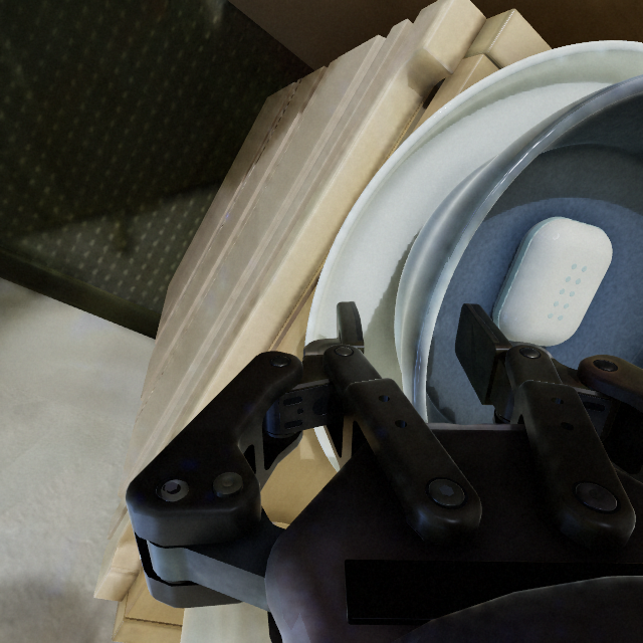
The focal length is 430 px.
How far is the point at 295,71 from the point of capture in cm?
81.7

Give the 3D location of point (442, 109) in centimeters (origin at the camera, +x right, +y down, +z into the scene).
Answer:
(4.6, -8.1, 16.6)

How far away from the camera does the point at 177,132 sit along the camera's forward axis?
0.81 m

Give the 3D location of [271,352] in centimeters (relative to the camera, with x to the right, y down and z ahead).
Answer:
(-1.4, 0.9, 12.3)

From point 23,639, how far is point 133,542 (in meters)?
0.15

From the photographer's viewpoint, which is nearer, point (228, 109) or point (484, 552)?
point (484, 552)

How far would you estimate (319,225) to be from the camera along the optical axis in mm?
227

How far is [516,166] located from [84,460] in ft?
1.75

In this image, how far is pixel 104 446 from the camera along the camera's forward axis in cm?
53.2

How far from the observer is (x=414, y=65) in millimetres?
204

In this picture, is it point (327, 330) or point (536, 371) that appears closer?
point (536, 371)

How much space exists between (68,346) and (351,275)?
621 mm

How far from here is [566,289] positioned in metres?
0.20

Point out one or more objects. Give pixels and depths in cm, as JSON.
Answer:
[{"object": "white rounded box", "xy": [536, 302], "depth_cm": 19.6}]

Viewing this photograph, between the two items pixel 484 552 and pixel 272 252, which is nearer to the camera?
pixel 484 552

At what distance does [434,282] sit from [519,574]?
8.8 cm

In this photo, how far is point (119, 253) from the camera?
34.00 inches

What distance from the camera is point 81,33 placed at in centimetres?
71.7
